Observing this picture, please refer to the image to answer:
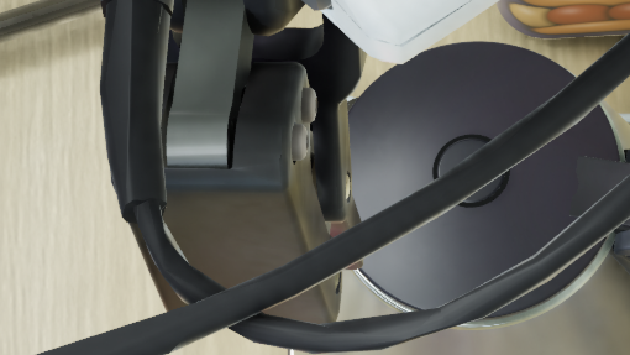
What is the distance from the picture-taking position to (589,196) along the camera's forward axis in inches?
30.57

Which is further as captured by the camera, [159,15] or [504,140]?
[159,15]

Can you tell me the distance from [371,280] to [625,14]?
0.742 ft

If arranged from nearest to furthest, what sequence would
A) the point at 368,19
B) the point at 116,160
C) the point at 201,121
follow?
the point at 368,19 < the point at 116,160 < the point at 201,121

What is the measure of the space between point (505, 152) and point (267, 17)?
3.64 inches

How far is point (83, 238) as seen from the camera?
994mm

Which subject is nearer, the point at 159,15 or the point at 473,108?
the point at 159,15

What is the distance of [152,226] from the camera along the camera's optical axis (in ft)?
1.220

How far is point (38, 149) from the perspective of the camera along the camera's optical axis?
1007mm

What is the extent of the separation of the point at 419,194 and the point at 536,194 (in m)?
0.418

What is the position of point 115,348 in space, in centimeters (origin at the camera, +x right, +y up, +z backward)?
(-2.4, -2.0, -35.6)

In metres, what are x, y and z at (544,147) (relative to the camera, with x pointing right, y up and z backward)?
(0.060, 0.008, -0.781)

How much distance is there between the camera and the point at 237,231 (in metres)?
0.448

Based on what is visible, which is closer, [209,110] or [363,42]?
[363,42]

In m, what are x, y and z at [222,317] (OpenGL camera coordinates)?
(-0.011, -0.017, -0.356)

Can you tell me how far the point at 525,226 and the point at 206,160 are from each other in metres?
0.346

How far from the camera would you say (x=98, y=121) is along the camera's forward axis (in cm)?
100.8

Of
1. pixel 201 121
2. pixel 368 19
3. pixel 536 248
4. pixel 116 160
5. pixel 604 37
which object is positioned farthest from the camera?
pixel 604 37

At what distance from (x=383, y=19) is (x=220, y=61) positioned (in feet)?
0.326

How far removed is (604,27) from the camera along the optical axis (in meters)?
0.983

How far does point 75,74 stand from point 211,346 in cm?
10.9

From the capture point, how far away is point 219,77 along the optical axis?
1.445 feet

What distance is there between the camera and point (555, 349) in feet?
2.596
